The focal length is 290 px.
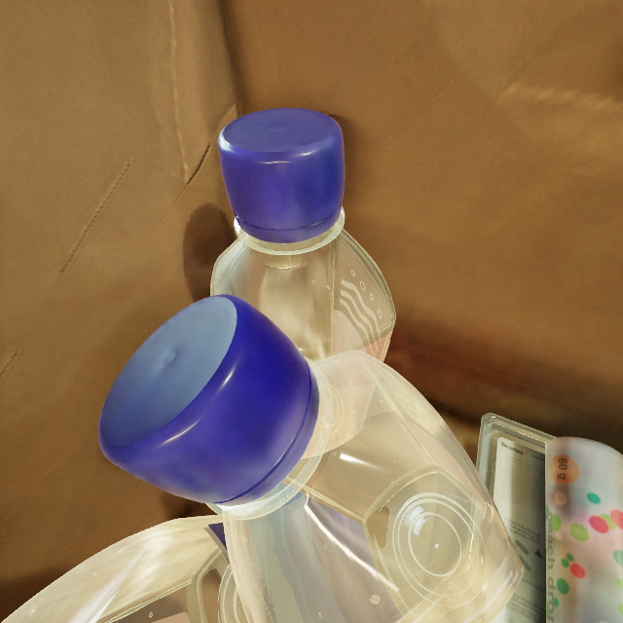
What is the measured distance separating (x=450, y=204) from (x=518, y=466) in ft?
0.510

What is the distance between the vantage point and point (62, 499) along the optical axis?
0.282 feet

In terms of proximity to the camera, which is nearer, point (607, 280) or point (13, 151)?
point (13, 151)

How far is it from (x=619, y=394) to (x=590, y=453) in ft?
0.104

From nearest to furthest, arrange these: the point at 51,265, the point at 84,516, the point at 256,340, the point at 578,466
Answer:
the point at 256,340 < the point at 51,265 < the point at 84,516 < the point at 578,466

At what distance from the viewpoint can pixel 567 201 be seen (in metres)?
0.089

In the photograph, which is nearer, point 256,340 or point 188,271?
point 256,340

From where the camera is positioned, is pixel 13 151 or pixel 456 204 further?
pixel 456 204

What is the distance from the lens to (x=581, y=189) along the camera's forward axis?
0.085 metres

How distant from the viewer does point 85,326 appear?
74 millimetres

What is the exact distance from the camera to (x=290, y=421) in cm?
4.3

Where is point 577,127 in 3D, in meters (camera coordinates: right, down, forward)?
(0.069, -0.048, 0.075)

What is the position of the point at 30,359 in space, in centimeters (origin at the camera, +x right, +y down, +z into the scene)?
(-6.3, 1.1, 6.5)

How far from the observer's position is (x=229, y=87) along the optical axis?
9.2 centimetres

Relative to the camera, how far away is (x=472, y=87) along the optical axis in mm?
76

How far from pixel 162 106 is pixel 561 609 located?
0.739 ft

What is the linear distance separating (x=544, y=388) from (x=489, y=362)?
3.0 cm

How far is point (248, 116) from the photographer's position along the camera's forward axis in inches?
2.80

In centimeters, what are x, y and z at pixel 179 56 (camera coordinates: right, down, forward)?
(-3.3, -6.5, 7.4)

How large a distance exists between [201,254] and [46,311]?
0.050 m

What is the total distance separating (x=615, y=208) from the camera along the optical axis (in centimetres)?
8.6

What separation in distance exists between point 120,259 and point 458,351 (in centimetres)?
15.6

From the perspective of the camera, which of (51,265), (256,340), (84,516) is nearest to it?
(256,340)
